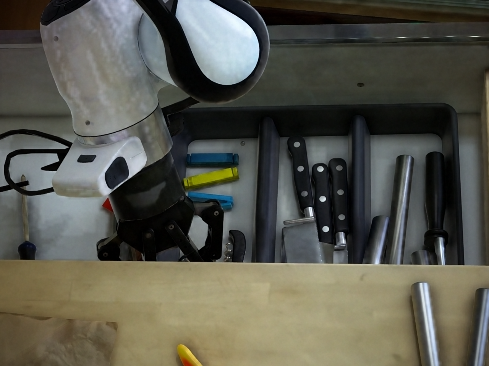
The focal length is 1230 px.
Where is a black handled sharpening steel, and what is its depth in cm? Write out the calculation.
Location: (437, 212)
Opposite edges: (425, 208), (445, 208)
Span in pixels = 445 − 425 = 20 px
Real span ≈ 2.2 cm
Distance = focal length × real span ÷ span in pixels = 1230 × 2.2 ÷ 20 = 135.3 cm
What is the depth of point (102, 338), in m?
1.17
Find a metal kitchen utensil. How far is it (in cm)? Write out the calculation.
Location: (430, 336)
Opposite edges: (416, 325), (435, 323)
Span in pixels = √((435 − 416)² + (325 − 323)²) = 19 px
Real span ≈ 1.8 cm
Distance = focal length × real span ÷ span in pixels = 1230 × 1.8 ÷ 19 = 116.5 cm
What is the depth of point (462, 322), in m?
1.13
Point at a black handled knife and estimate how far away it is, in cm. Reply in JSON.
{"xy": [322, 214], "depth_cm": 139.9}
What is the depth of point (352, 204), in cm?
138.3
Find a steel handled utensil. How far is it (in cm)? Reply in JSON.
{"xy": [397, 241], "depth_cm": 135.3}
